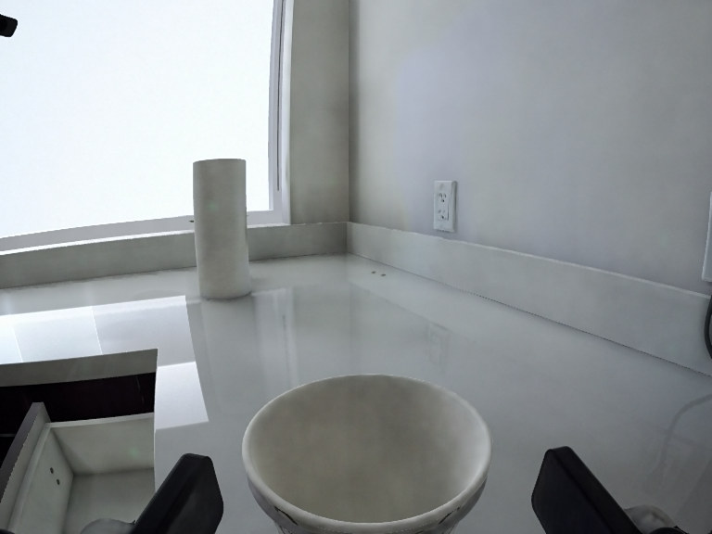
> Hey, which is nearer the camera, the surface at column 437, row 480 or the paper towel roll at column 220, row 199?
surface at column 437, row 480
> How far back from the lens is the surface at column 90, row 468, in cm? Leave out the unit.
34.1
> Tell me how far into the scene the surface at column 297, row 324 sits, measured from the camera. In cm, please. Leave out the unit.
55.0
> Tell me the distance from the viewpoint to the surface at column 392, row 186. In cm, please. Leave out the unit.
96.8
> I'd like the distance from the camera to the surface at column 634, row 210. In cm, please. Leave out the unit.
40.4
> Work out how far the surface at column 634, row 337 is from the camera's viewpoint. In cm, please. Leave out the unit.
40.1
